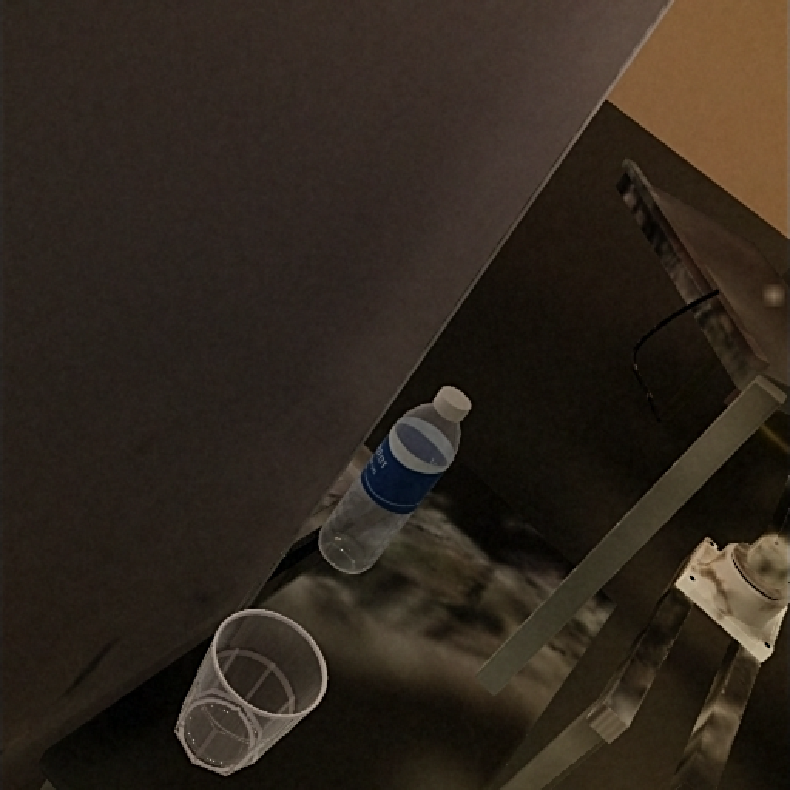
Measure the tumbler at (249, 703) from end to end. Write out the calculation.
Physical size ≈ 11.2 cm
Endpoints: (217, 772), (290, 620)
Apparent size = √((290 - 217)² + (772 - 620)²) = 169 px
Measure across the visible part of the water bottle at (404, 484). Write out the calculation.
Physical size ≈ 5.9 cm
Endpoints: (370, 459), (424, 499)
Apparent size = √((424 - 370)² + (499 - 459)²) = 67 px
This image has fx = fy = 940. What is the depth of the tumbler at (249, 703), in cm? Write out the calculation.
Distance = focal length × physical size / apparent size = 940 × 11.2 / 169 = 62.3 cm
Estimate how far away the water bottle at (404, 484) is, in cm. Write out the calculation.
Distance = focal length × physical size / apparent size = 940 × 5.9 / 67 = 82.8 cm
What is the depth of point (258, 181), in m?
0.344
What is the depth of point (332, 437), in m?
0.647
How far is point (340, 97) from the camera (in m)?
0.345
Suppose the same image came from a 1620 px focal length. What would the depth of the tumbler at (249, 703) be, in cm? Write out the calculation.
Distance = focal length × physical size / apparent size = 1620 × 11.2 / 169 = 107.4 cm
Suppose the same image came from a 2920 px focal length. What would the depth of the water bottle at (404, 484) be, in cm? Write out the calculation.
Distance = focal length × physical size / apparent size = 2920 × 5.9 / 67 = 257.1 cm
